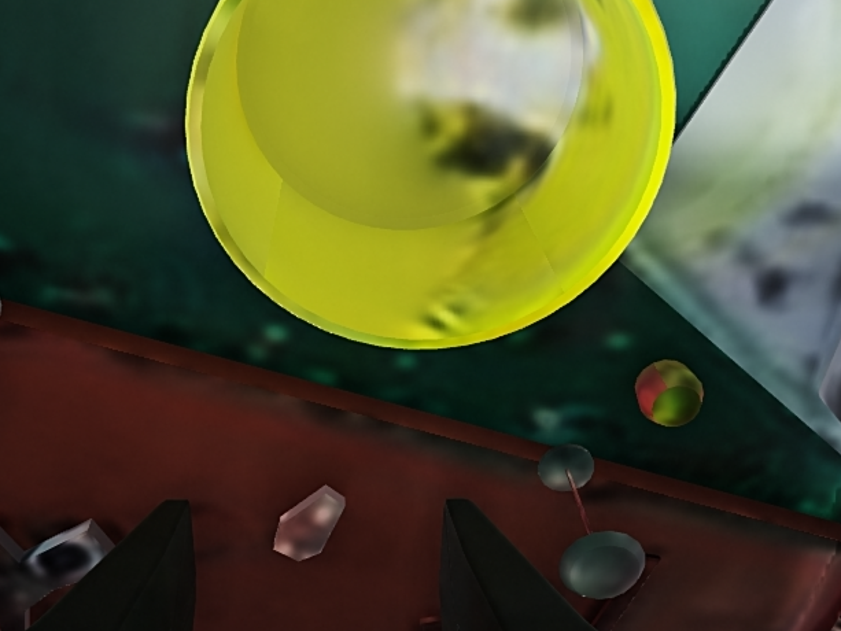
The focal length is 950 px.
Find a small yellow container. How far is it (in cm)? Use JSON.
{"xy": [456, 87], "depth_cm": 10.1}
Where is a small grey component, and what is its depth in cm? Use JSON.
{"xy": [18, 578], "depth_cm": 12.3}
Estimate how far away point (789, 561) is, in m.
0.128
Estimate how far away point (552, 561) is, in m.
0.127
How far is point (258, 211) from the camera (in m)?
0.092
